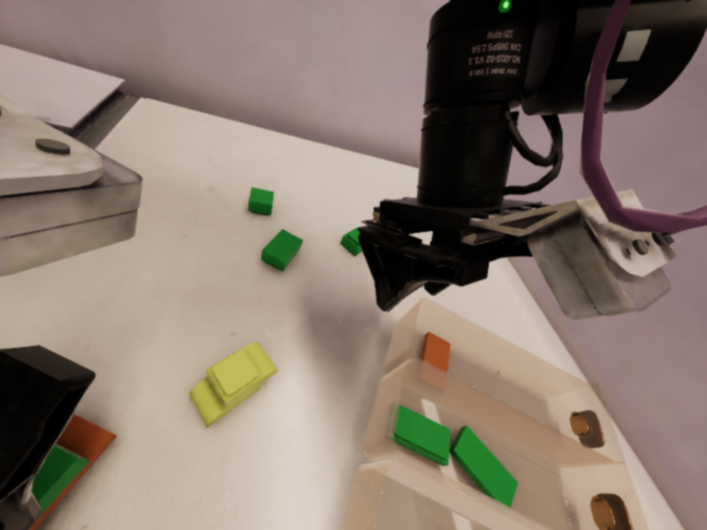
Width of the green toy brick at (279, 253) greater than 2 cm?
Yes
What's the depth of the translucent container at (508, 364) in this frame? Give it in centimeters. No need to be exact. Number only.
33
Estimate the actual length of the green toy brick at (279, 253). Give it in centimeters. No need to be exact. Number only.
5
